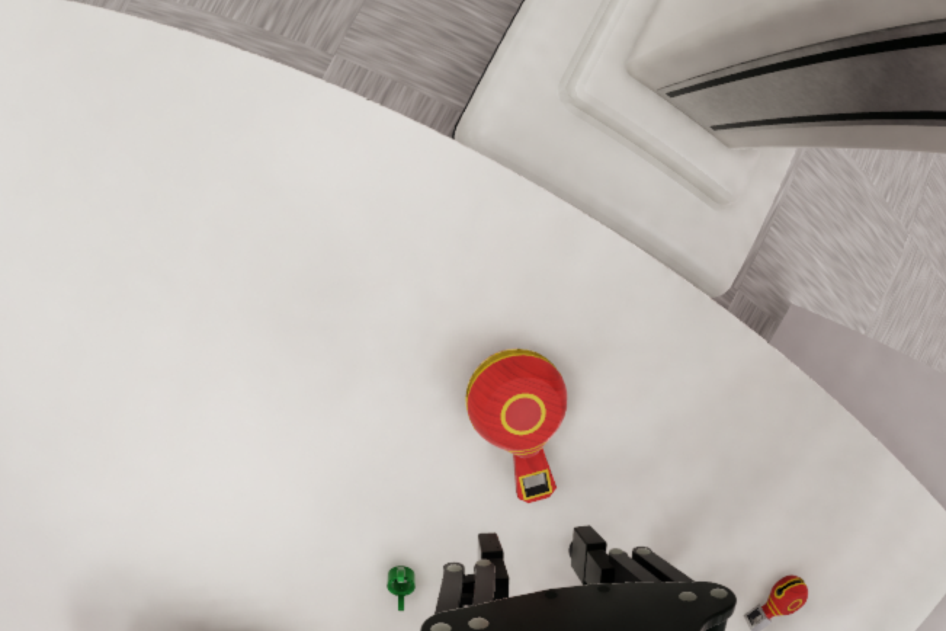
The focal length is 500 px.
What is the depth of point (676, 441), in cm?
28.1
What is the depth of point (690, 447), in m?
0.283
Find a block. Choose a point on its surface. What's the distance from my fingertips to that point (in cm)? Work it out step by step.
Where the fingertips would meet: at (537, 553), depth ≈ 18.4 cm
Block: at (518, 419), depth ≈ 23.2 cm
Forward = object depth - fingertip depth = 23.2 - 18.4 = 4.8 cm
Right of the fingertips ≈ 0.0 cm
Down from the fingertips ≈ -4.9 cm
Total distance = sqrt(forward^2 + right^2 + down^2) = sqrt(4.8^2 + 0.0^2 + (-4.9)^2) = 6.9 cm
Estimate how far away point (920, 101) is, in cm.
20.7
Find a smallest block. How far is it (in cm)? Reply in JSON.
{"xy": [779, 596], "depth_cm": 32.2}
